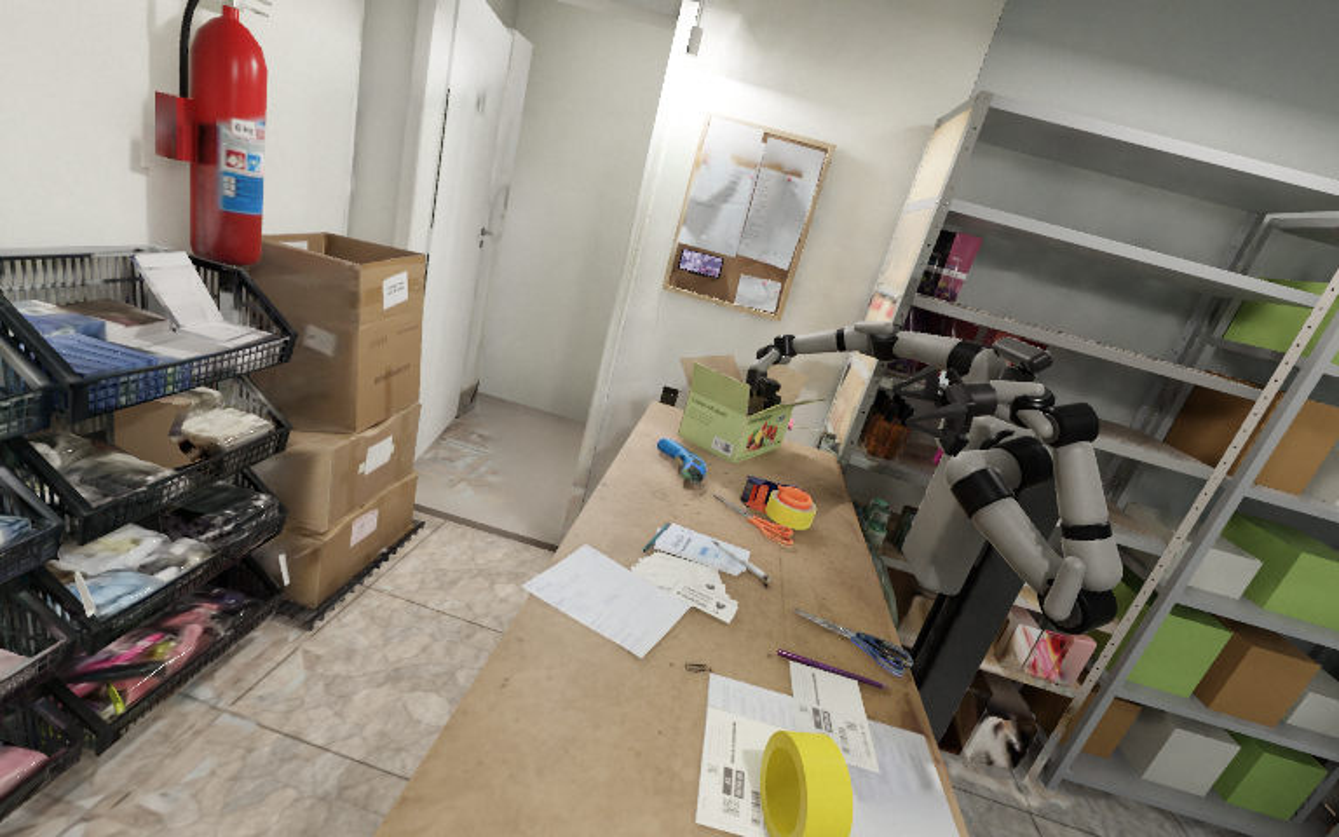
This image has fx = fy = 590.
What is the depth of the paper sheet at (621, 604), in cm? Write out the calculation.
Real span ≈ 20.7 cm
Opposite edges: (554, 565), (667, 632)
Apparent span = sqrt((667 - 554)^2 + (632 - 565)^2) = 131 px
Distance from the camera = focal length * real span / apparent span = 590 * 20.7 / 131 = 93.2 cm
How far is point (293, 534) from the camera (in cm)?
186.4
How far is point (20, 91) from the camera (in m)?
1.202
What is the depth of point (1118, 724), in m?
2.105
